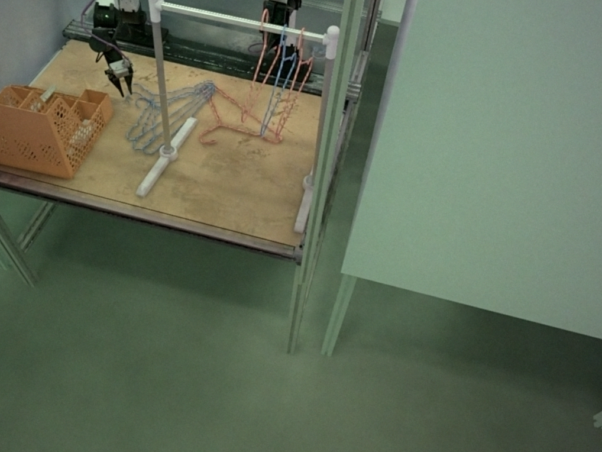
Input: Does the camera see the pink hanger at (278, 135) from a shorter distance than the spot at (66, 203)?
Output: yes
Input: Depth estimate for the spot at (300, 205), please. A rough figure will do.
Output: 1.7 meters
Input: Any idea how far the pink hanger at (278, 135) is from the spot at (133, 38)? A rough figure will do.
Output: 1.1 meters
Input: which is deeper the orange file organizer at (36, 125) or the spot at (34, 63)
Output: the spot at (34, 63)
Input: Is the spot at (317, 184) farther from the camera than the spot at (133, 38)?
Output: no
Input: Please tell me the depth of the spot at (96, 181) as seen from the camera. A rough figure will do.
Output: 1.7 meters
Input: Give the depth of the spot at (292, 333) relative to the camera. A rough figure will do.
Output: 2.1 meters
